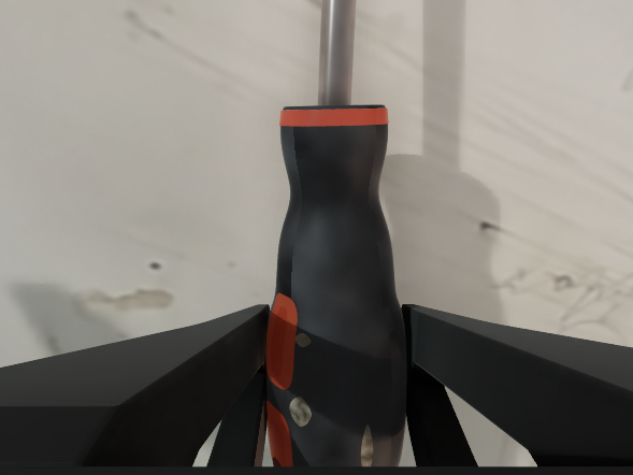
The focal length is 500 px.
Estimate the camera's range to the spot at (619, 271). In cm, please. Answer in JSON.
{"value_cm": 12.5}
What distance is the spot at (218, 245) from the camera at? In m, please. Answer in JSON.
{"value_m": 0.122}
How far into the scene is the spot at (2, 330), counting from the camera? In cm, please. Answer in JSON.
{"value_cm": 12.9}
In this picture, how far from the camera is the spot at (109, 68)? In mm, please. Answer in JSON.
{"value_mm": 109}
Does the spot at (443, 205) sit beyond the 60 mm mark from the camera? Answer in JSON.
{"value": true}
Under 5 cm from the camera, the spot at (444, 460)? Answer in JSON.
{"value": false}
